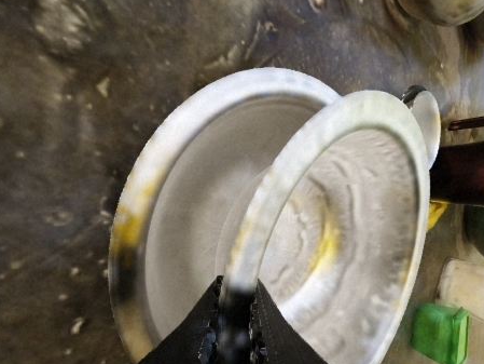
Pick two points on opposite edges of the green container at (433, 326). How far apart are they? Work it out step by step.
Real size ≈ 10.5 cm
Opposite edges: (427, 357), (438, 304)
Size in the image = √((438 - 427)² + (357 - 304)²) = 54 px
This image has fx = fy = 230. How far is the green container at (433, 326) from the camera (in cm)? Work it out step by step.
Distance = focal length · real size / size in the image = 230 · 10.5 / 54 = 44.7 cm
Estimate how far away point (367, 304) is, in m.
0.17
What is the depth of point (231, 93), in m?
0.12
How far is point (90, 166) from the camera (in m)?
0.15
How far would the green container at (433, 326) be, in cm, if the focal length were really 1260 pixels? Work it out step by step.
Distance = focal length · real size / size in the image = 1260 · 10.5 / 54 = 245.0 cm
